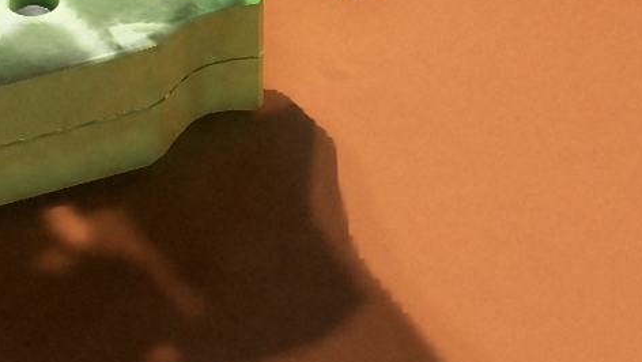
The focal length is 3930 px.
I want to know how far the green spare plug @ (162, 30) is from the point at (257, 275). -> 1.2 in
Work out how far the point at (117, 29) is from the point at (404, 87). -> 1.5 in
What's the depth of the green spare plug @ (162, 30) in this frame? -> 16.9 in
